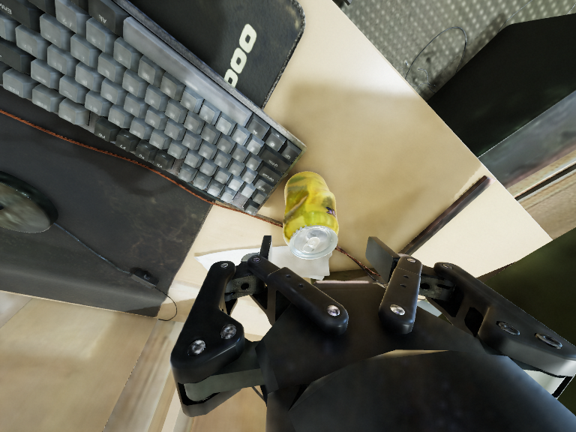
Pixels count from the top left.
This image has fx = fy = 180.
The z-distance from the camera to the yellow soda can located at <314, 229> is 0.18 m.
The real-world distance between the yellow soda can located at <314, 229> and the spot at <247, 384> is approximately 0.14 m.
As for the black desk mat located at <118, 229> and the spot at <229, 339>, the farther away is the black desk mat located at <118, 229>.
Of the spot at <247, 384> and the spot at <98, 256>, the one with the larger depth is the spot at <98, 256>.
Weighing the spot at <142, 404> against the spot at <260, 2> for camera distance, the nearer is the spot at <260, 2>.
The vector from the spot at <260, 2> to the black desk mat located at <118, 229> has a length of 0.41 m.
The distance between the lens and the spot at <20, 108> is 0.20 m.
Seen from the camera, the spot at <400, 177> lies at a depth of 0.28 m.
